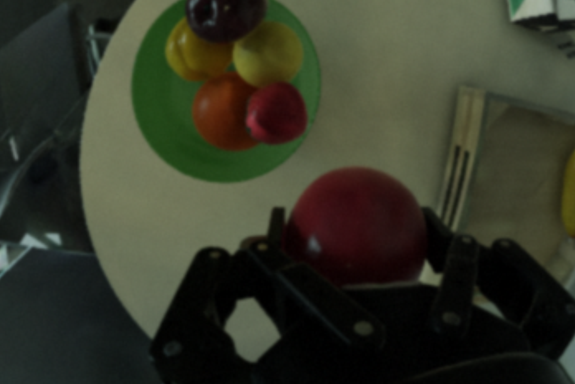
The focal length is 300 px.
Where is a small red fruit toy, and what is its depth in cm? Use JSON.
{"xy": [266, 121], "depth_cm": 19.5}
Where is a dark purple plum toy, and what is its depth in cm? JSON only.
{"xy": [232, 10], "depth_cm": 15.1}
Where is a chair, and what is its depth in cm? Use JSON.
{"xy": [42, 53], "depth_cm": 60.6}
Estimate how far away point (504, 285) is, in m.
0.12
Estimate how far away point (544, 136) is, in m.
0.32
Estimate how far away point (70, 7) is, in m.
0.58
